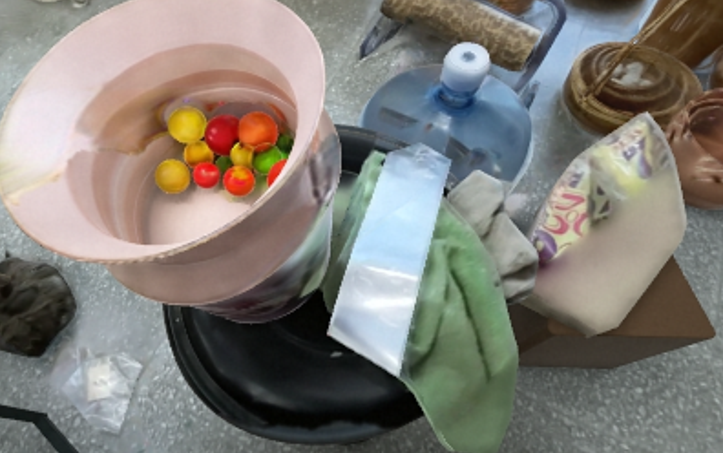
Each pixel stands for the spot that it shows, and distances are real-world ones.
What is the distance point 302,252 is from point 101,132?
0.497ft

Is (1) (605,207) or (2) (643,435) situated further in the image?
(2) (643,435)

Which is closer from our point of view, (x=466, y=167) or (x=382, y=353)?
(x=382, y=353)

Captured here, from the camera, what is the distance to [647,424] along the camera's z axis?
2.515ft

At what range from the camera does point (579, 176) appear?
630 mm

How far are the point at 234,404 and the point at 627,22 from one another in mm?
1384

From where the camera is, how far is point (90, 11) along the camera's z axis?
1196 mm

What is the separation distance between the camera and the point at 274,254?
0.772ft

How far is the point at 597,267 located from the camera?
22.78 inches

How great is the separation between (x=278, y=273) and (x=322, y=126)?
0.096 m

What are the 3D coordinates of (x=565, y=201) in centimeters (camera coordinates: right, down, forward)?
(26.1, -3.2, 60.0)

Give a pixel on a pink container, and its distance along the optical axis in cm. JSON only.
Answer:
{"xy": [187, 41], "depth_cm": 26.0}

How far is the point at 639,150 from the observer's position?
26.29 inches

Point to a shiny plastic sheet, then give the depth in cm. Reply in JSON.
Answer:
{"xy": [402, 196], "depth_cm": 37.1}

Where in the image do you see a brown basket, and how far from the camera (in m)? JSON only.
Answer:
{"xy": [669, 84], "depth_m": 1.034}

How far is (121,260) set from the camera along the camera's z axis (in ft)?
0.536

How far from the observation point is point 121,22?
245mm

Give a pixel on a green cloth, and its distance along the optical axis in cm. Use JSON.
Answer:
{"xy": [470, 327], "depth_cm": 34.1}

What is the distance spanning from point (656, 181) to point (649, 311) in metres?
0.180

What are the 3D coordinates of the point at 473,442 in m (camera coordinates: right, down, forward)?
(0.081, 0.163, 0.332)

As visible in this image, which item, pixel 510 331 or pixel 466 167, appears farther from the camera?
pixel 466 167
